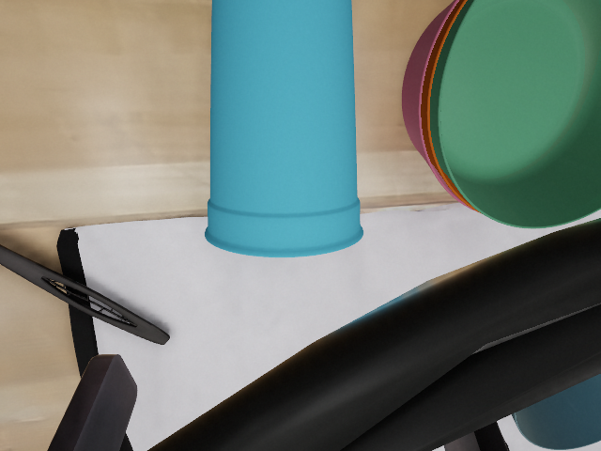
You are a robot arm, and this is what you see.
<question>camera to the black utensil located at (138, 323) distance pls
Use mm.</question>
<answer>220 mm</answer>
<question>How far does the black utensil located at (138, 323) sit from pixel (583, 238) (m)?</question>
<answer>0.235 m</answer>
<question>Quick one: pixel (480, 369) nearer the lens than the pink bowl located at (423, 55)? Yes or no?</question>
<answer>Yes</answer>
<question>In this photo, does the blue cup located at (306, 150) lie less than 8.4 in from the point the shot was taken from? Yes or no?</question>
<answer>Yes</answer>
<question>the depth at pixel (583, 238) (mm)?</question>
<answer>23 mm</answer>
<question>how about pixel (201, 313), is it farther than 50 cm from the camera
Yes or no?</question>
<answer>No</answer>
